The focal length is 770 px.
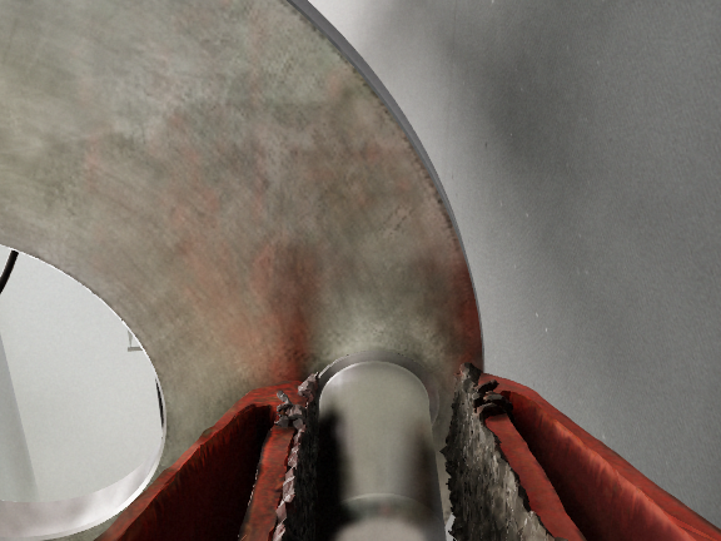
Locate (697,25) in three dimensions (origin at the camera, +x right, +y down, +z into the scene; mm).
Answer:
(69, -50, 157)

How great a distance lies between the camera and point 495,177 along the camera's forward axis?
281 mm

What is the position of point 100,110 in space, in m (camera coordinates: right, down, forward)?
(-0.029, -0.018, 0.084)

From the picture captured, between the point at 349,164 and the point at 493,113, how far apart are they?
0.20 m

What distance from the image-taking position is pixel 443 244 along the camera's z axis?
0.302ft

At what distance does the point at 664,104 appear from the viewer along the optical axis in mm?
170

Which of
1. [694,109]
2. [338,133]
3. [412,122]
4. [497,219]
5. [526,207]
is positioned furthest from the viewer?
[412,122]

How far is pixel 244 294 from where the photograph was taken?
9.5cm

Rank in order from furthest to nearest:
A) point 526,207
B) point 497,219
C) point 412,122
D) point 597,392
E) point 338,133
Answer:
point 412,122
point 497,219
point 526,207
point 597,392
point 338,133

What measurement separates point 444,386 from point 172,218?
0.136ft

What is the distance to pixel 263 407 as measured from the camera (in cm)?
8.7

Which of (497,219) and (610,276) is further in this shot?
(497,219)

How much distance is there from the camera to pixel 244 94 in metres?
0.08

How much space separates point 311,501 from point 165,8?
0.05m

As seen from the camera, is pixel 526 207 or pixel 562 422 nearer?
pixel 562 422

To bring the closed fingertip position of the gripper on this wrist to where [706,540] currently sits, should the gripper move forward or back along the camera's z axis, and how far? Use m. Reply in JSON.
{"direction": "back", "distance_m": 0.047}

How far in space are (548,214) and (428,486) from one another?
166mm

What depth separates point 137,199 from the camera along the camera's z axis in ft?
0.29

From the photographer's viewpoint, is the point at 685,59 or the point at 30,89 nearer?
the point at 30,89

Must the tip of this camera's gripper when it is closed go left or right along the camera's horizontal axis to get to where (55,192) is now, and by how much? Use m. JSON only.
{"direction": "left", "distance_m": 0.038}

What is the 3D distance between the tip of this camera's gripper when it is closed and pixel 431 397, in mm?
10

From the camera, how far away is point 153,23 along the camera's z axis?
0.261 feet

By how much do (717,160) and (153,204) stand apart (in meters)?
0.12

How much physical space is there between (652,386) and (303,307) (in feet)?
0.39

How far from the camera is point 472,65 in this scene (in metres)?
0.30

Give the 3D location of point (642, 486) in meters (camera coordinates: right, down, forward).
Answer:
(0.023, 0.017, 0.061)

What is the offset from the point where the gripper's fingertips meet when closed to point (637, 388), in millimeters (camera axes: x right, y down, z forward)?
(66, 6, 91)
